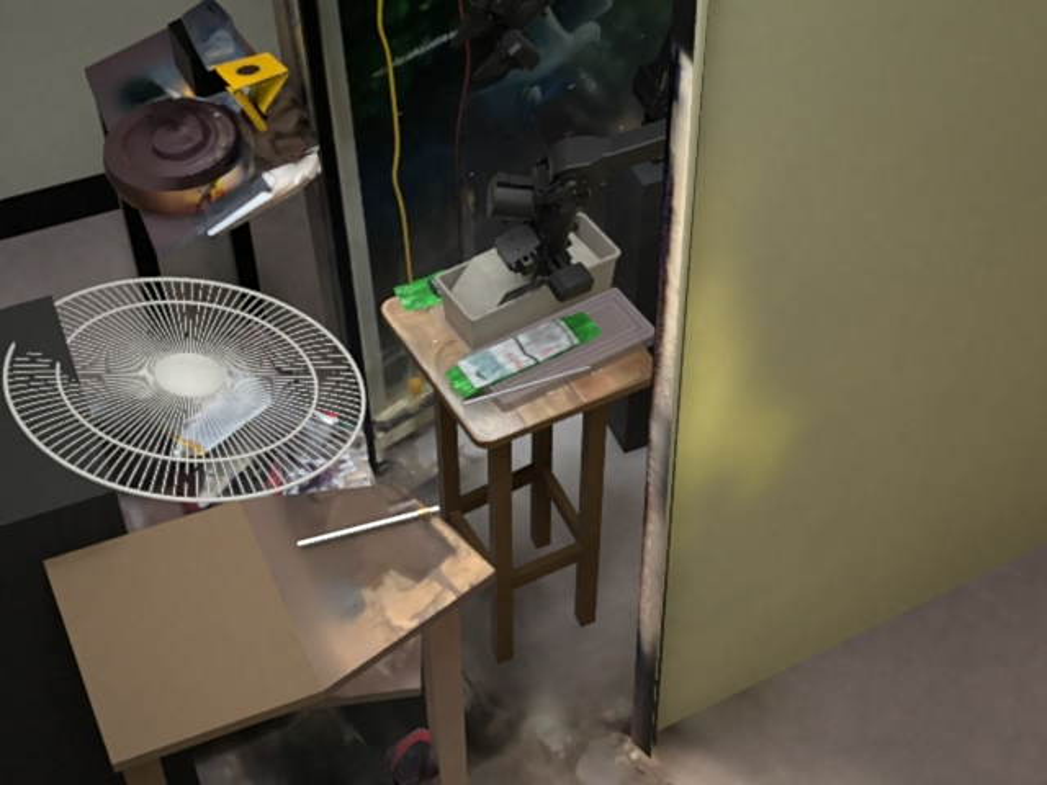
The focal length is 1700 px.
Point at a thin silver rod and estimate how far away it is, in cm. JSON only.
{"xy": [367, 527], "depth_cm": 221.2}
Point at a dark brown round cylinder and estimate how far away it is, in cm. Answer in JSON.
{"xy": [187, 162], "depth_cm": 257.4}
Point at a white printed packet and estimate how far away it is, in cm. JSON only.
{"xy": [489, 358], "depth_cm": 256.4}
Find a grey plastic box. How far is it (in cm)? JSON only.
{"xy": [506, 324], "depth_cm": 260.5}
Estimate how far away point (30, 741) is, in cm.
246.6
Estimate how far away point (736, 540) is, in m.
2.650
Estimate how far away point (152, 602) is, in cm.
214.4
